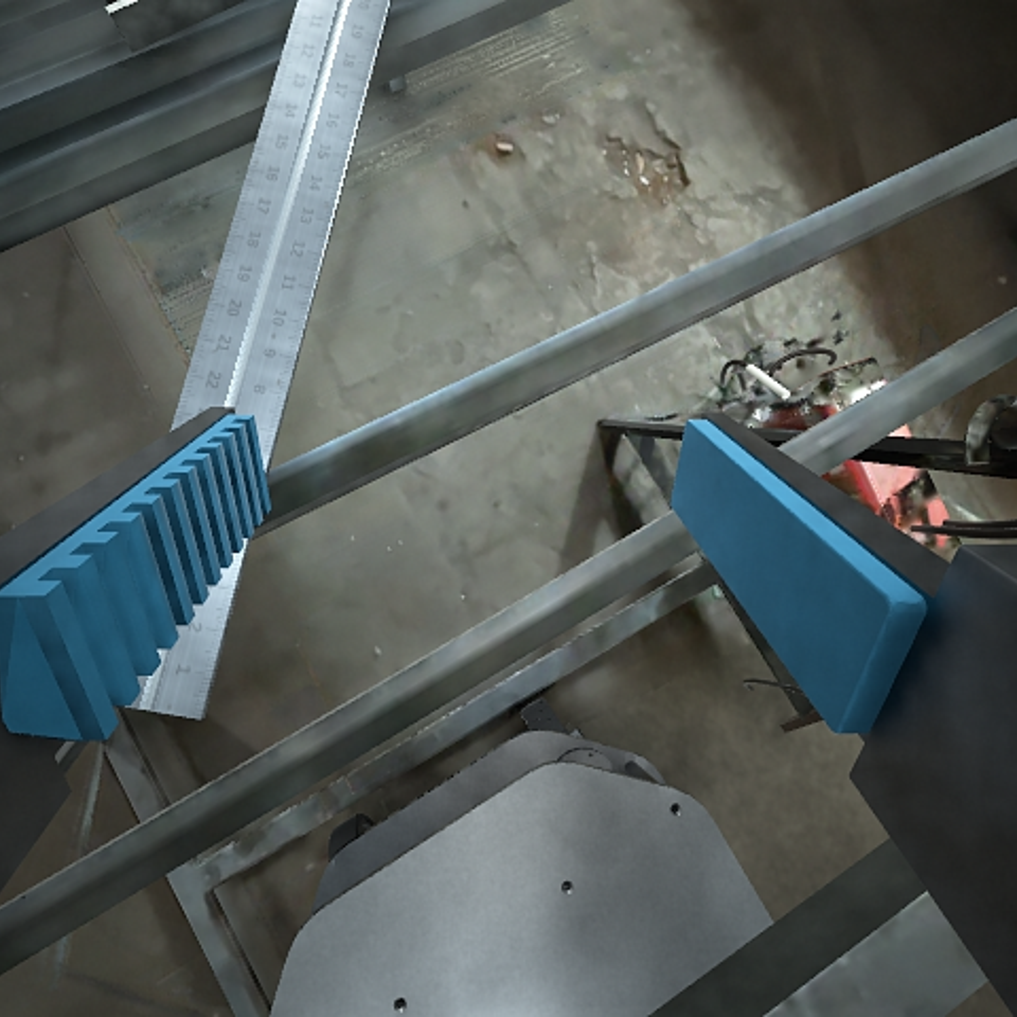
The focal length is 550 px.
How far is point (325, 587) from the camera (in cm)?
98.6
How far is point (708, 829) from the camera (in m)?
0.59
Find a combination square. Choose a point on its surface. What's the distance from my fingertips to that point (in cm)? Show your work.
Where the fingertips would meet: at (472, 461), depth ≈ 9.0 cm
Combination square: at (316, 126), depth ≈ 15.1 cm
Forward = object depth − fingertip depth = 15.1 − 9.0 = 6.1 cm
Right of the fingertips ≈ -4.6 cm
Down from the fingertips ≈ -9.8 cm
Straight-line distance = √(forward² + right² + down²) = √(6.1² + (-4.6)² + (-9.8)²) = 12.4 cm
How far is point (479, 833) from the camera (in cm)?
56.9
